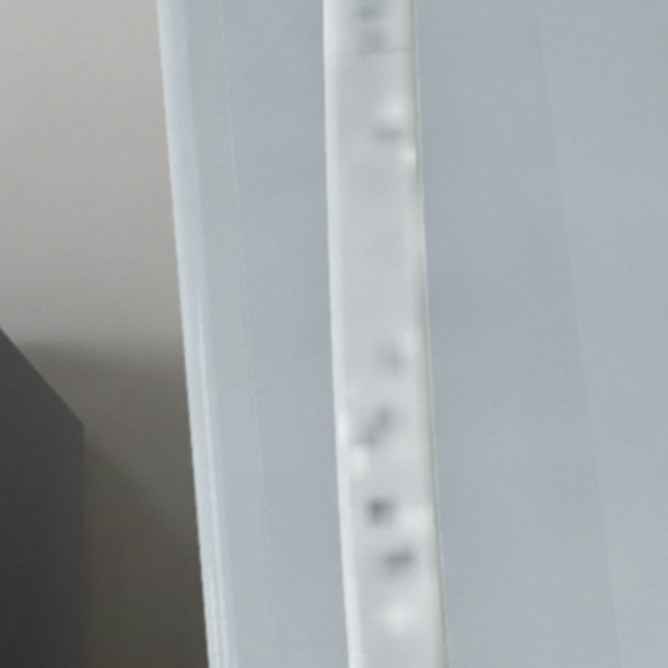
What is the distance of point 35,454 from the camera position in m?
0.839

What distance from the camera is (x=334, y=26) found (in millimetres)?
125

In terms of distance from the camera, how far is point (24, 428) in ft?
2.693

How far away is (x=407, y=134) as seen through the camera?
0.397 feet

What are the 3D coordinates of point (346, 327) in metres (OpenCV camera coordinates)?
(0.001, 0.000, 0.116)

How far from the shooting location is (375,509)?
112mm

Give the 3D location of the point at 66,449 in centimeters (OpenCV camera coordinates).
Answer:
(-13.5, 5.9, 91.0)

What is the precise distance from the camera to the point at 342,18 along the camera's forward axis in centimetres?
12.5

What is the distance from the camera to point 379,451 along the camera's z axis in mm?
113

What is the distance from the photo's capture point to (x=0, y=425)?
2.548ft

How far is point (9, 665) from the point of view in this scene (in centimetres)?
77.2
